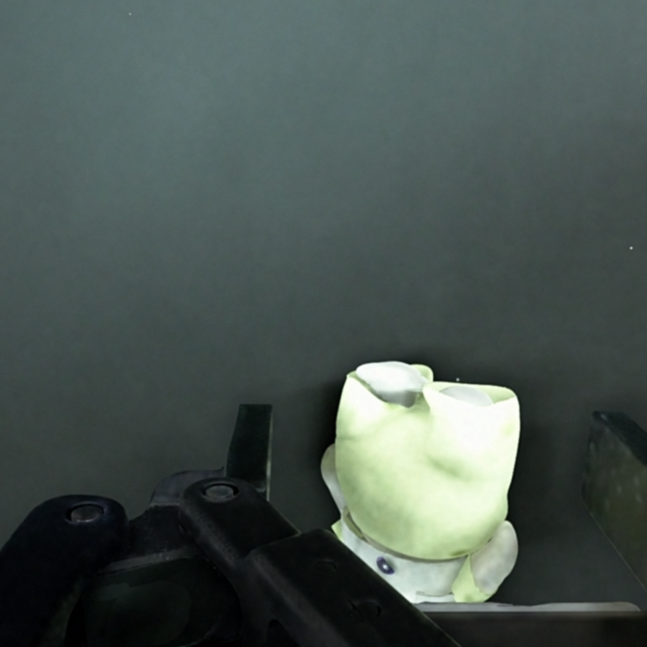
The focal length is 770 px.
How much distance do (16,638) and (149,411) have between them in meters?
0.099

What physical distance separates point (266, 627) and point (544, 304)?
0.365 feet

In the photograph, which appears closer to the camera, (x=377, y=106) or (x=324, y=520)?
(x=377, y=106)

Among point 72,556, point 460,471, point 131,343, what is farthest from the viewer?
point 131,343

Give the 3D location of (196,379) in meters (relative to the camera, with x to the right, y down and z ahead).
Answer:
(-0.029, 0.013, 0.179)

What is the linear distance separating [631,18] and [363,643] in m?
0.143

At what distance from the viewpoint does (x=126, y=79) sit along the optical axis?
0.162 metres

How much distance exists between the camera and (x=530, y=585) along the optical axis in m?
0.197

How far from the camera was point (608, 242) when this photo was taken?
0.175 metres

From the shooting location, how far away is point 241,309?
176mm

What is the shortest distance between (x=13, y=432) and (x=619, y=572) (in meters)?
0.153

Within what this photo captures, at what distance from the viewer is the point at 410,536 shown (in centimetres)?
15.6

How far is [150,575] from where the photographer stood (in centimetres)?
11.0

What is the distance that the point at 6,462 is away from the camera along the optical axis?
18.2 centimetres

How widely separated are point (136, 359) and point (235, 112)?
0.060m

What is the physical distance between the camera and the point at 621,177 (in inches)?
6.76

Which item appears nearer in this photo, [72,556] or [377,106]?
[72,556]

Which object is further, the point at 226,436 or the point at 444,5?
the point at 226,436

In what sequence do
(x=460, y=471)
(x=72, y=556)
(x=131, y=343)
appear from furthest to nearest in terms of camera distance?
(x=131, y=343), (x=460, y=471), (x=72, y=556)

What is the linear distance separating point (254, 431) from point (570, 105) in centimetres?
9.7

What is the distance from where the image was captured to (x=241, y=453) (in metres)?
0.135

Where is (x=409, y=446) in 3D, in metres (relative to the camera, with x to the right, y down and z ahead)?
(0.017, 0.025, 0.157)

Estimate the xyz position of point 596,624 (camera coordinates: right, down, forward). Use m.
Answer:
(0.033, 0.036, 0.092)
